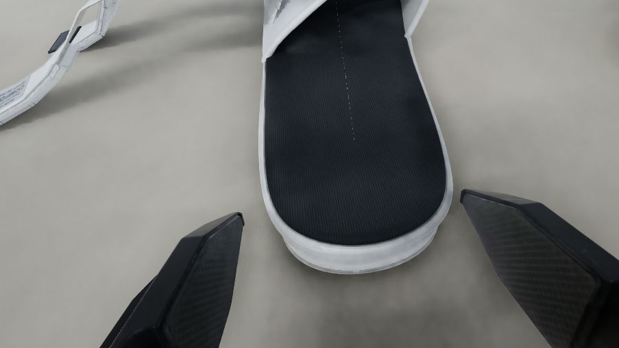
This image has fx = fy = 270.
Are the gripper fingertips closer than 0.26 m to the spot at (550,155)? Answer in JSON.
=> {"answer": true}
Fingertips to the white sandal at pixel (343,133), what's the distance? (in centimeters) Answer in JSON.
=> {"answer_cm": 3.2}
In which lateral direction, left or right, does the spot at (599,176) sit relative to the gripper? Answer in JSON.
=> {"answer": "right"}
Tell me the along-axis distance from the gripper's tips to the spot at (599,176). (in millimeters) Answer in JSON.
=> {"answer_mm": 24}
